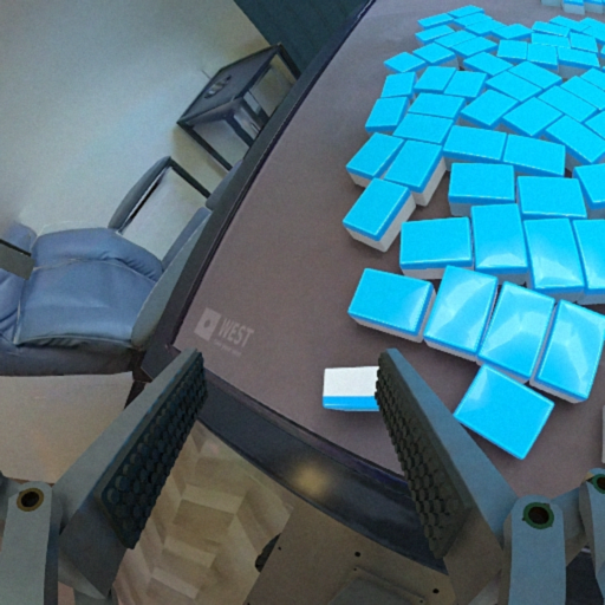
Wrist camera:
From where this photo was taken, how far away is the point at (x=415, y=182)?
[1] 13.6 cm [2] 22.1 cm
[2]
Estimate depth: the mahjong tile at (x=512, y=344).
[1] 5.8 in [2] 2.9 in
[1]
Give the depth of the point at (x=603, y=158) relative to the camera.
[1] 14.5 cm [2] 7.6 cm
[1]
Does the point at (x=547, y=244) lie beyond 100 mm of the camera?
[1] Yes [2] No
[1]
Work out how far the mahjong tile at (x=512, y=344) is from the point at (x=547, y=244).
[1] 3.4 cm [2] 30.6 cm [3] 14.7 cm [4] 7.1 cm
[4]
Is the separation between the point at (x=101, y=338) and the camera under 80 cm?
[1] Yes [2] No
[1]
